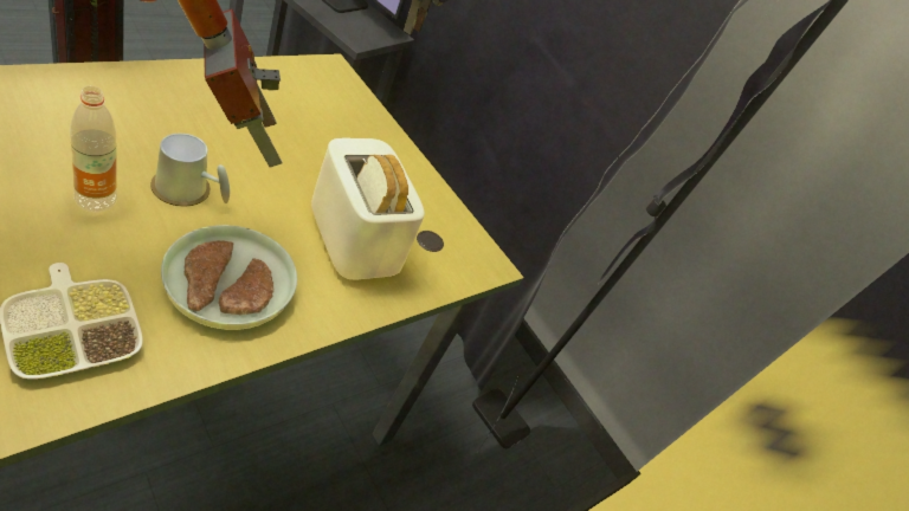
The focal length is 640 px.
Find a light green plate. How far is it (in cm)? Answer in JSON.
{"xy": [264, 246], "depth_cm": 112.4}
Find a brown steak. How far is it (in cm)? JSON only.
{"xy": [199, 293], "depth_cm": 100.7}
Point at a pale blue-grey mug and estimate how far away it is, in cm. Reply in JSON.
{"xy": [187, 165], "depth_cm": 108.8}
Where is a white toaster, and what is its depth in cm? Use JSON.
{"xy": [381, 241], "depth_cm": 109.4}
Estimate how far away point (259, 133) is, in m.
0.905
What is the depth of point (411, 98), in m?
2.110
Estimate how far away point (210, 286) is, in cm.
102.1
